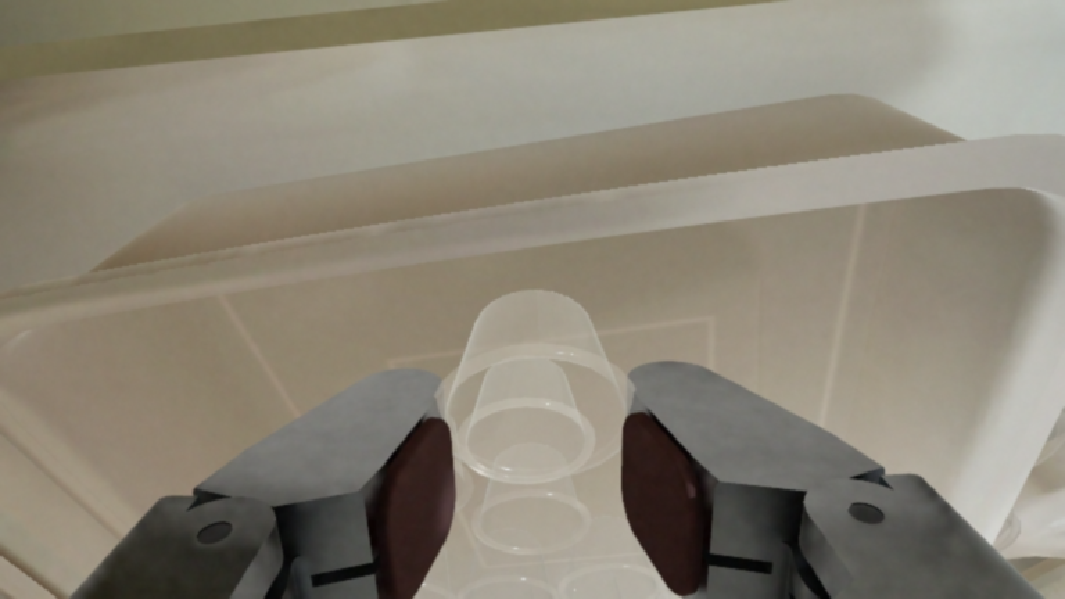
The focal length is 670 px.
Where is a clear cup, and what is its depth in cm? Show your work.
Pixel: (541, 365)
Edges: (477, 319), (579, 472)
Apparent span = √((579 - 477)² + (472 - 319)²) = 184 px
Actual span ≈ 4.4 cm
Depth = focal length · actual span / apparent span = 670 · 4.4 / 184 = 16.0 cm
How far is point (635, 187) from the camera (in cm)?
12.1
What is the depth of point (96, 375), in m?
0.176
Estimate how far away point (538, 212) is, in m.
0.120
